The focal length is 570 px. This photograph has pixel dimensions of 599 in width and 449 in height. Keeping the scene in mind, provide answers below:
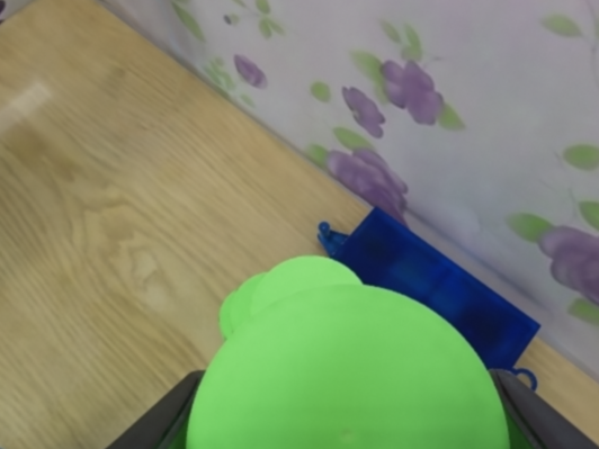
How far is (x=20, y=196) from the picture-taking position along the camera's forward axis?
519 millimetres

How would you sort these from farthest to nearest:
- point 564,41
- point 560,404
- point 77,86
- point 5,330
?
point 77,86 > point 5,330 > point 560,404 > point 564,41

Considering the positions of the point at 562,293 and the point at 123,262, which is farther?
the point at 123,262

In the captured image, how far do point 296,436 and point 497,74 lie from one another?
0.271 m

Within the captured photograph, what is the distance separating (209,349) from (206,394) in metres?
0.387

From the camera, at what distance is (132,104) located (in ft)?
1.816

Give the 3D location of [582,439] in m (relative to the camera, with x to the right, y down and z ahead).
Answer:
(0.036, 0.027, 0.072)

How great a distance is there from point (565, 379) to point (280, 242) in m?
0.248

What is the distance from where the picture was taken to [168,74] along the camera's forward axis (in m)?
0.566

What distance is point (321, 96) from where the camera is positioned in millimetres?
434

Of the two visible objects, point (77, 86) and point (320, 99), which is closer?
point (320, 99)

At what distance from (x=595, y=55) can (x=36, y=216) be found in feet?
1.473

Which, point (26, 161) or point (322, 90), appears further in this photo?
point (26, 161)

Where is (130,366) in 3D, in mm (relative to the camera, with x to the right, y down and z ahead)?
(-131, 110, 452)

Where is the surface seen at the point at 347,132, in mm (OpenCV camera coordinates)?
(37, -72, 445)

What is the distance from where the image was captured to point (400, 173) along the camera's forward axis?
436mm

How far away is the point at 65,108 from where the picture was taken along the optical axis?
55.5 centimetres

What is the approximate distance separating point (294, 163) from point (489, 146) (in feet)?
0.688

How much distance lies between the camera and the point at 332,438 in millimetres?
76

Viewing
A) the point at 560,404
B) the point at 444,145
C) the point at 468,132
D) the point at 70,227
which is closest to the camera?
the point at 468,132

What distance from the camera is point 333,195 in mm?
503

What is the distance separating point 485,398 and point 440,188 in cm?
34.9

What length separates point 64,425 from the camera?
17.21 inches
